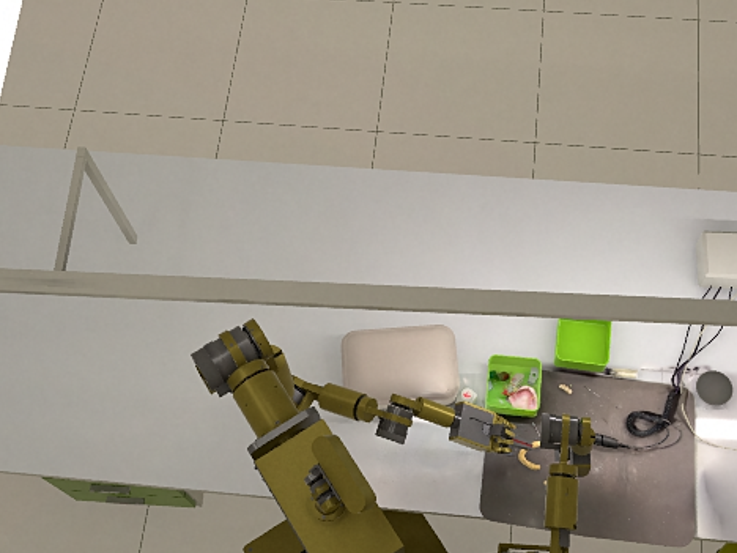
Q1. Say the depth of the green plastic basket near (x=507, y=361). Give it in m. A rough figure will do. Digits only.
A1. 2.8

Q2. What's the spatial distance between pixel (x=673, y=382) and pixel (x=556, y=350) (m)? A rough figure will do. Digits only.
A2. 0.3

Q3. how far is it pixel (x=515, y=454) to the green plastic basket near (x=507, y=361)
Give it in m. A rough figure will do. Digits only.
A3. 0.2

Q4. Using depth, how far is pixel (x=293, y=486) from pixel (x=553, y=385) (m)? A rough figure will do. Digits only.
A4. 0.9

